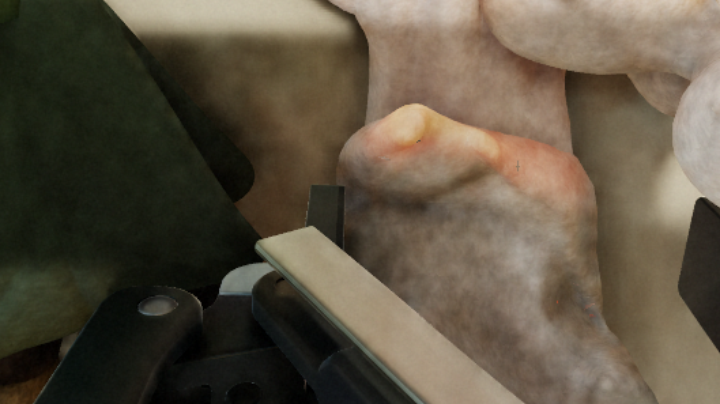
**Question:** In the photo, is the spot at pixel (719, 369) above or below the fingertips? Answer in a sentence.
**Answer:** The spot at pixel (719, 369) appears below the fingertips in the photo.

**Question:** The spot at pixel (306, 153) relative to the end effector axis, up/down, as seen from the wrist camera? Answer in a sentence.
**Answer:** The vertical component of the spot at pixel (306, 153)'s offset from the gripper axis, in the wrist image, is 4 mm up.

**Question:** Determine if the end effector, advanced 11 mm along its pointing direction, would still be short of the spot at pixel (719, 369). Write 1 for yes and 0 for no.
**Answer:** 1

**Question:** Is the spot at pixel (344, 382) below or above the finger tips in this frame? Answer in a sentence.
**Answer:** In the frame, the spot at pixel (344, 382) is below the finger tips.

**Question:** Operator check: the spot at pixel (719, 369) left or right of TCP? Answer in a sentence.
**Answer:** With the gripper as reference, the spot at pixel (719, 369) sits to the right.

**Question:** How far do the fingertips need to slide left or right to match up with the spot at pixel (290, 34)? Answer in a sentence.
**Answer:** The sideways correction needed to align the end effector with the spot at pixel (290, 34) is 46 mm left.

